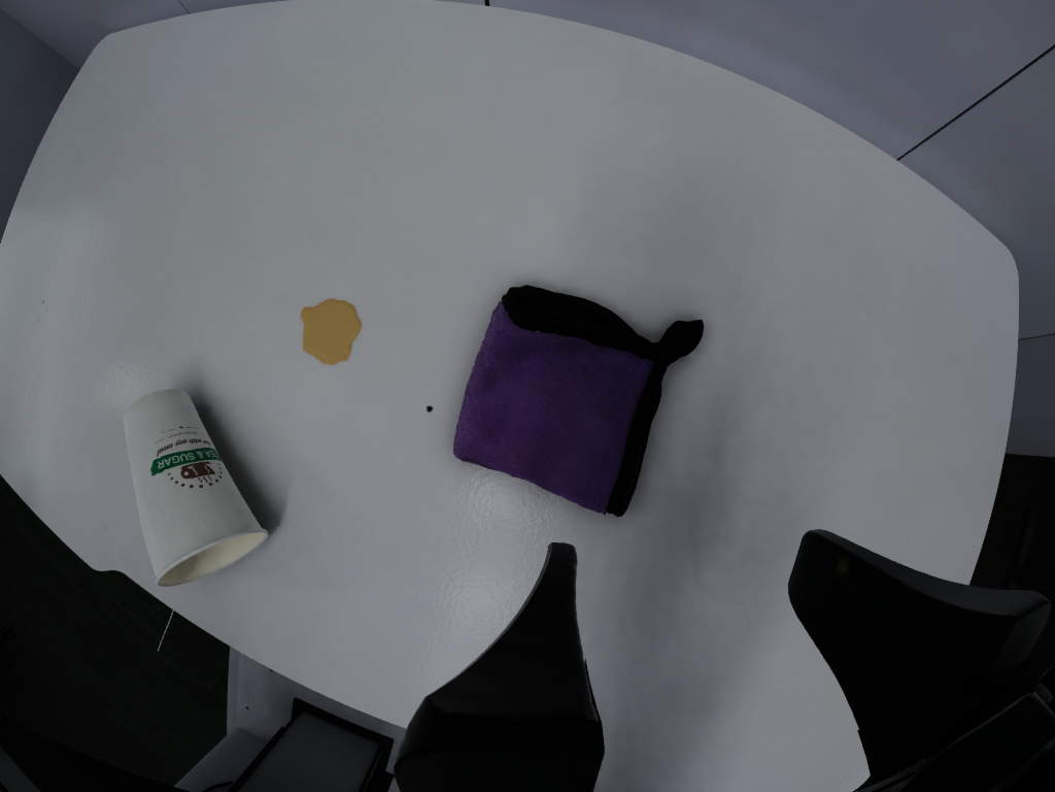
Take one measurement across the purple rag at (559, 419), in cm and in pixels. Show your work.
Real span ≈ 11.3 cm
Edges: (535, 484), (603, 307)
Span in pixels = √((603 − 535)² + (484 − 307)²) = 190 px
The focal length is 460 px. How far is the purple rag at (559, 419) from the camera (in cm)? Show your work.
Distance = focal length × real span ÷ span in pixels = 460 × 11.3 ÷ 190 = 27.4 cm
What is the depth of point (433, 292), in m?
0.286
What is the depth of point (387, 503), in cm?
28.2
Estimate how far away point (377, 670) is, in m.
0.279
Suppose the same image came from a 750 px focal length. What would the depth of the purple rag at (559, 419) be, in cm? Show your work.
Distance = focal length × real span ÷ span in pixels = 750 × 11.3 ÷ 190 = 44.6 cm
